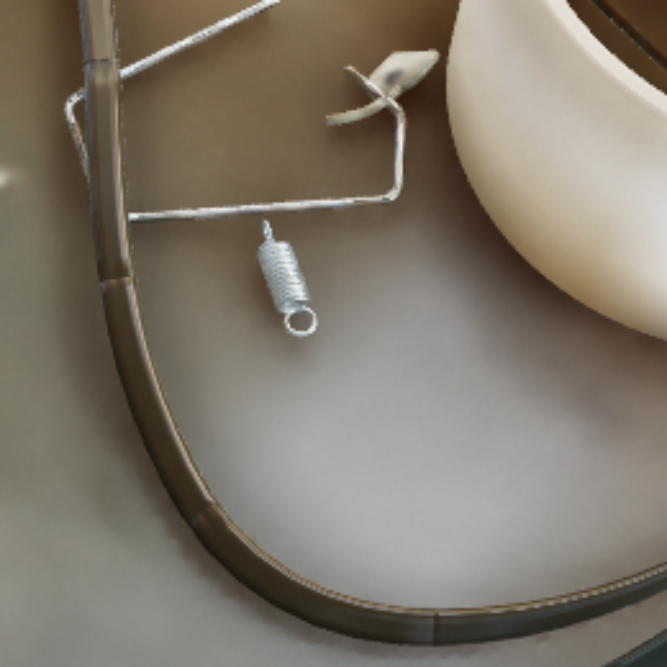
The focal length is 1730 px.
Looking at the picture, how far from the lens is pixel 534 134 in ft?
0.756

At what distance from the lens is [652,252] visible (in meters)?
0.230

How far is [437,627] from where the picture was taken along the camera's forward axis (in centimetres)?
22.5

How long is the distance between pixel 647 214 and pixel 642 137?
0.049ft

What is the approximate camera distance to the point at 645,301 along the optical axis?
0.241m

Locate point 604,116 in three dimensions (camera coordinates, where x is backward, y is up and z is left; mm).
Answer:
(-214, 27, -34)

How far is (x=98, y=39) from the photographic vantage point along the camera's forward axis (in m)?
0.258

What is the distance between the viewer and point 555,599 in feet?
0.745

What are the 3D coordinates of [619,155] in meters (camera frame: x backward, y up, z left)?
(-0.218, 0.023, -0.036)

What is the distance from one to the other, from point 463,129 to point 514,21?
1.33 inches

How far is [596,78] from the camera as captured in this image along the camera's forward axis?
211 mm

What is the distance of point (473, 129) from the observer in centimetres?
24.9
